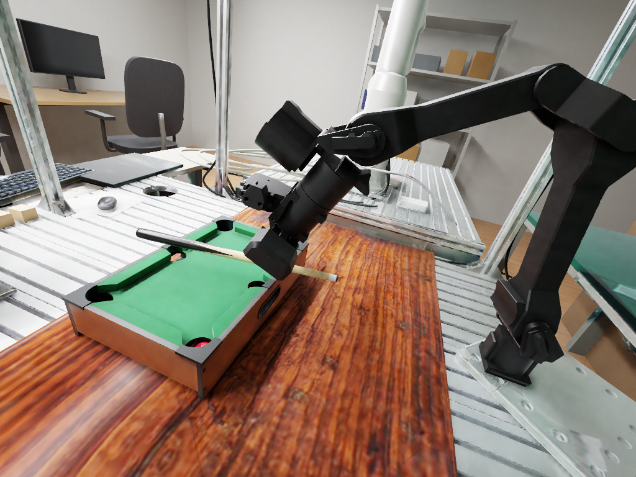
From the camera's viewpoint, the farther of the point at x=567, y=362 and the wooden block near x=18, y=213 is the wooden block near x=18, y=213.
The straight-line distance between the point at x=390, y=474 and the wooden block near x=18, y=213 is 89cm.
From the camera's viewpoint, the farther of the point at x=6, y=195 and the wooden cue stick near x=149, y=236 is the point at x=6, y=195.
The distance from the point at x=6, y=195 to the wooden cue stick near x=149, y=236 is 57cm.
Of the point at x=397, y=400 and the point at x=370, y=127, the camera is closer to the point at x=370, y=127.
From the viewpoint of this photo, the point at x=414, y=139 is 31cm away.
